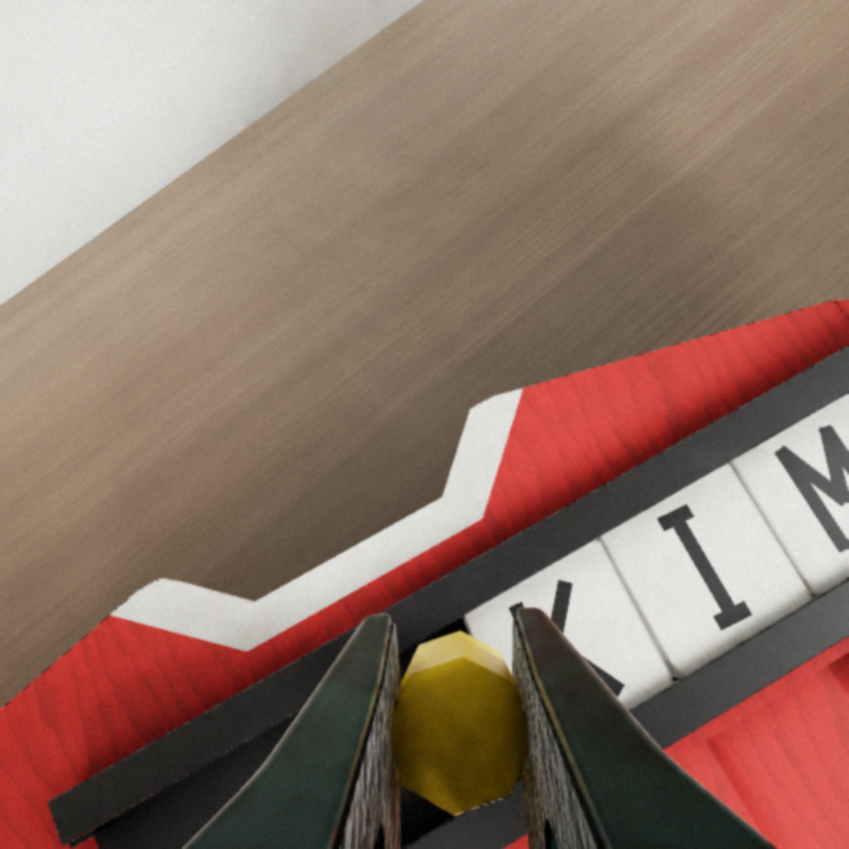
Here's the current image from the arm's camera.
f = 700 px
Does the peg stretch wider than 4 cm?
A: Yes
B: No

B: No

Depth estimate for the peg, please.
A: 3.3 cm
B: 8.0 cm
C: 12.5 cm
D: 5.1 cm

B: 8.0 cm

